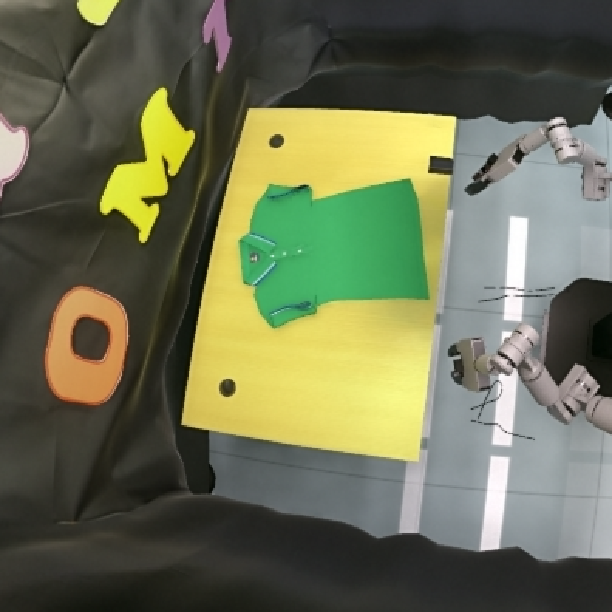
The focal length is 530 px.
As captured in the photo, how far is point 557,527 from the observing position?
198.1 centimetres

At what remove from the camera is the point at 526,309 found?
2.239 m

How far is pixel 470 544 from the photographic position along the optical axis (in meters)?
2.060

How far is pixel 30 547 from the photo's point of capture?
0.950 m

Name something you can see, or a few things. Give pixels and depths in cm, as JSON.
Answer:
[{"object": "green polo shirt", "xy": [374, 231], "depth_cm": 170.6}]

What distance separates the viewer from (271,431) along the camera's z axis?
1634 millimetres

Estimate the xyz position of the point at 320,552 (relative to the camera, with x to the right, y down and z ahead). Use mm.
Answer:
(18, 658, 1319)

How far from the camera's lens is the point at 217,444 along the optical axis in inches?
95.84

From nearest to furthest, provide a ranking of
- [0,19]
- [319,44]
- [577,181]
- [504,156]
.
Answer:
1. [0,19]
2. [504,156]
3. [319,44]
4. [577,181]

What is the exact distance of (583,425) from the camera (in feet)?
6.748

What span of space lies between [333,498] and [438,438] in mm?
541

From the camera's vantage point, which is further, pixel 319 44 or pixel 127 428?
pixel 319 44

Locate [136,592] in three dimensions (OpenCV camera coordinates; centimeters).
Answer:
(-35.0, 54.0, 89.2)

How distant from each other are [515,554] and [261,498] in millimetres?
1293

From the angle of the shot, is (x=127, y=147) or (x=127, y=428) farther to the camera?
(x=127, y=428)

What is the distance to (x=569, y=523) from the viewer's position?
1972mm

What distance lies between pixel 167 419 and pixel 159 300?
1.752 feet

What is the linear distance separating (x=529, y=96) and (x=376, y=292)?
141.2 centimetres
